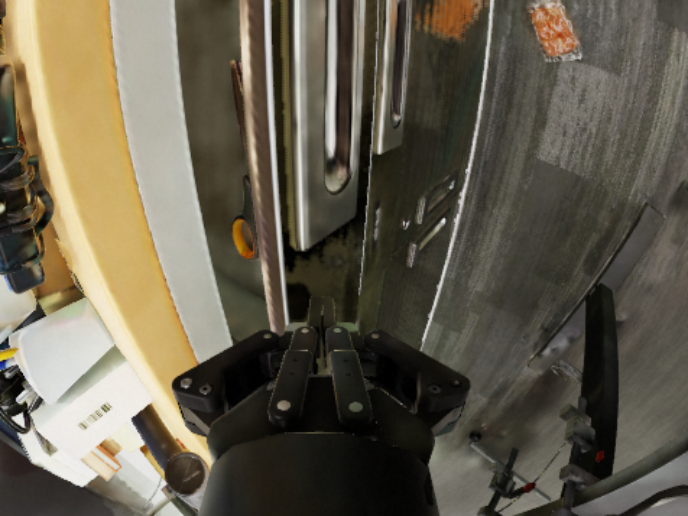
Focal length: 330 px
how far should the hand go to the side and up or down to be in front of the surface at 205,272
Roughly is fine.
left: 8 centimeters, up: 2 centimeters
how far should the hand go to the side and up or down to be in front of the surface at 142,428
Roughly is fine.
left: 25 centimeters, down: 23 centimeters
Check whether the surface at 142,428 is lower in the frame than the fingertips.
yes
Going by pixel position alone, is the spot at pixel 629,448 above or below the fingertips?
below
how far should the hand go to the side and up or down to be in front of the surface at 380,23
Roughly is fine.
right: 5 centimeters, up: 22 centimeters
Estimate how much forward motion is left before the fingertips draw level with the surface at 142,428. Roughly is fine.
about 8 centimeters
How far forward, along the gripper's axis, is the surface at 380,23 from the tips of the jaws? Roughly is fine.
about 11 centimeters
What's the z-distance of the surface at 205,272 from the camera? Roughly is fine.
about 21 centimeters
